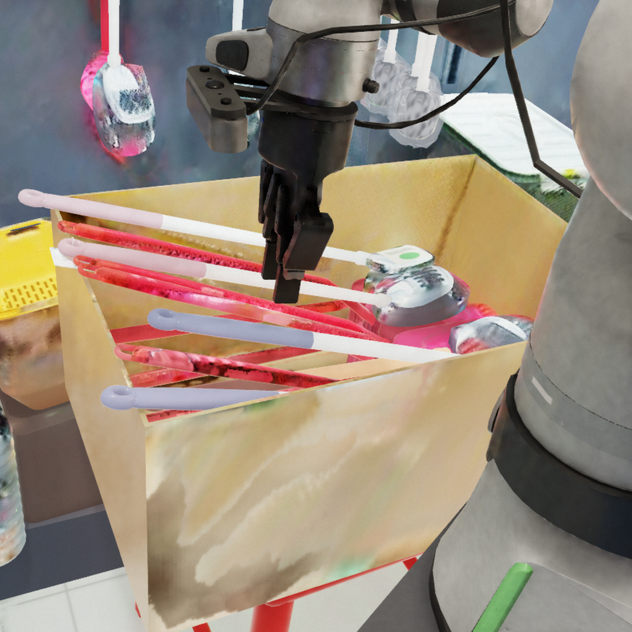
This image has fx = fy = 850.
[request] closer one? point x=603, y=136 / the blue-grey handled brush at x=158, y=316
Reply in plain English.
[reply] Between point x=603, y=136 and the blue-grey handled brush at x=158, y=316, the lens is nearest to point x=603, y=136.
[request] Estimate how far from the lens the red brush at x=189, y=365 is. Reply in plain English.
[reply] The camera's distance to the red brush at x=189, y=365 comes out to 72.6 cm.
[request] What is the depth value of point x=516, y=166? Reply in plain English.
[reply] Measured from the camera, point x=516, y=166 is 135.7 cm away.
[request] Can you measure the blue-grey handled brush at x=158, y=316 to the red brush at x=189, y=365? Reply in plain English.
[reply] As the crow flies, the blue-grey handled brush at x=158, y=316 to the red brush at x=189, y=365 is 5.1 cm.
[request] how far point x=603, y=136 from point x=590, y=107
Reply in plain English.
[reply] Going straight from point x=603, y=136 to point x=590, y=107 covers 1.0 cm.
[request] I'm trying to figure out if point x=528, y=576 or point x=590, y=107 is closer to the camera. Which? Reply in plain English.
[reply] Of point x=590, y=107 and point x=528, y=576, the one nearer the lens is point x=590, y=107.
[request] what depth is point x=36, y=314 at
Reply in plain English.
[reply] In this image, the depth of point x=36, y=314 is roughly 111.2 cm.
